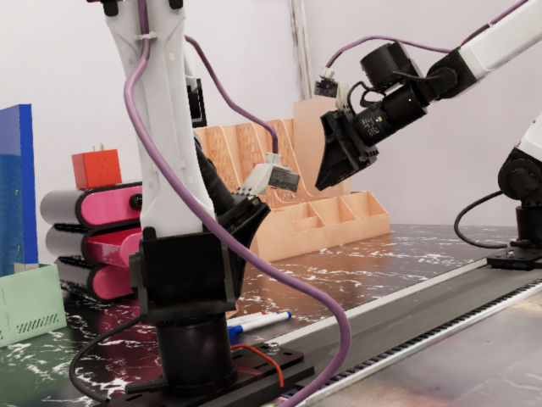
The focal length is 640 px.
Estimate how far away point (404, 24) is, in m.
1.484
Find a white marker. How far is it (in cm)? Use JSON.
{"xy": [256, 325], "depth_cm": 77.3}
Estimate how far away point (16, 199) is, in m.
0.903
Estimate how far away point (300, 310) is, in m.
0.834
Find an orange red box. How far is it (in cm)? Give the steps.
Pixel: (103, 175)
Opposite edges: (73, 168), (119, 161)
Apparent span = sqrt((119 - 73)**2 + (168 - 161)**2) = 47 px
Actual span ~ 7.8 cm
Depth = focal length * actual span / apparent span = 640 * 7.8 / 47 = 106.2 cm
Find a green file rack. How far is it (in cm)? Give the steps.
Pixel: (24, 292)
Opposite edges: (23, 272), (33, 336)
Apparent span = sqrt((33 - 23)**2 + (336 - 272)**2) = 65 px
Actual span ~ 9.0 cm
Depth = focal length * actual span / apparent span = 640 * 9.0 / 65 = 88.6 cm
